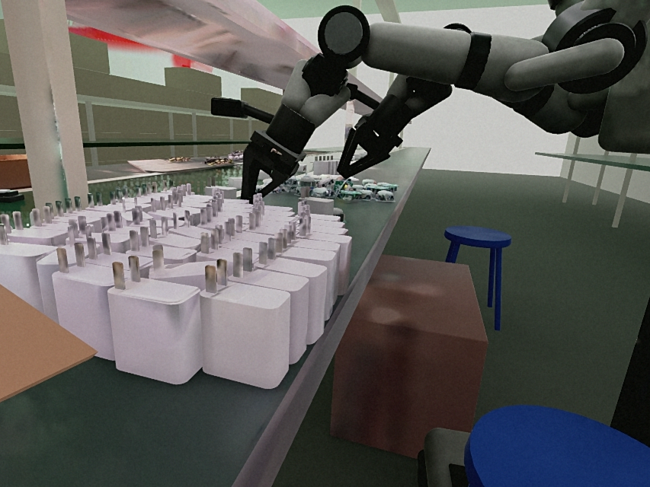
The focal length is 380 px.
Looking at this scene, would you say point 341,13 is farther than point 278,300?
Yes

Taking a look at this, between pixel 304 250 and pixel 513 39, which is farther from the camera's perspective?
pixel 513 39

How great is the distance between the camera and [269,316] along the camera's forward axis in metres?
0.207

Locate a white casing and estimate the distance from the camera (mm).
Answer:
(263, 280), 244 mm

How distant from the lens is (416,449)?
1.086 m

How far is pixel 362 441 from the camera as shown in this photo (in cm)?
112.9

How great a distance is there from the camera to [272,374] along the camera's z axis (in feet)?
0.713

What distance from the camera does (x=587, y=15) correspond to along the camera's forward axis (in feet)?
1.372

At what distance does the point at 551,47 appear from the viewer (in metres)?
0.454

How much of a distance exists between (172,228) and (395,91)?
41.8cm

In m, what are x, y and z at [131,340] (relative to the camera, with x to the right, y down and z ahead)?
(-0.113, 0.057, 0.218)

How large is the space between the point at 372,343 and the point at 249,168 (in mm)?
686

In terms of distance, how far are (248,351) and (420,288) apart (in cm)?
111.3

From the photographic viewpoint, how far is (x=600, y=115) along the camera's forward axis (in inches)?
24.87

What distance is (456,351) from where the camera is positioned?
3.226ft

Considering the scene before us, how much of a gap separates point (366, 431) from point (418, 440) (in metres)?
0.146

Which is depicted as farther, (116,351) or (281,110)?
(281,110)

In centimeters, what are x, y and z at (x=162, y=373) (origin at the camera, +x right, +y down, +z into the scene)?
(-9.5, 7.6, 21.8)
